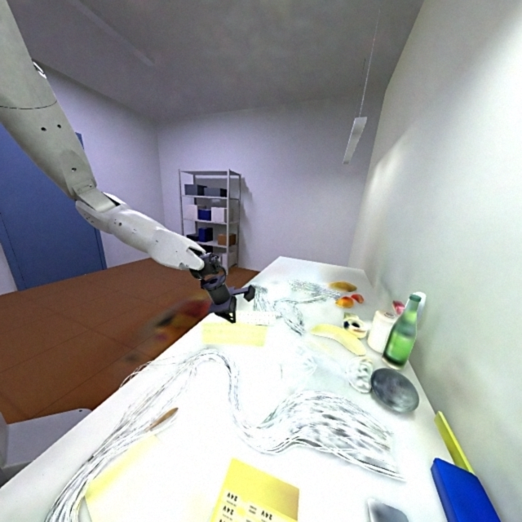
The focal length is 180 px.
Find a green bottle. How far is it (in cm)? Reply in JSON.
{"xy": [395, 345], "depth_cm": 62.4}
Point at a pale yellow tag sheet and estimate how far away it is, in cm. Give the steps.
Position in the image: (210, 331)
Opposite edges: (200, 330), (266, 334)
Size in the image = sqrt((266 - 200)^2 + (334 - 330)^2) = 66 px
Real size ≈ 22.4 cm
Depth = focal length * real size / size in the image = 180 * 22.4 / 66 = 61.1 cm
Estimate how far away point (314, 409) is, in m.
0.450
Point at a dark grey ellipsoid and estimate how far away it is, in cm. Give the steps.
Position in the image: (396, 387)
Opposite edges: (382, 402), (406, 378)
Size in the image = sqrt((406 - 382)^2 + (402 - 378)^2) = 34 px
Real size ≈ 10.0 cm
Depth = focal length * real size / size in the image = 180 * 10.0 / 34 = 52.9 cm
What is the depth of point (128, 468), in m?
0.360
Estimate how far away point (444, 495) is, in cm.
34.2
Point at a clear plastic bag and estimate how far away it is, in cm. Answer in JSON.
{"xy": [298, 371], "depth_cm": 57.5}
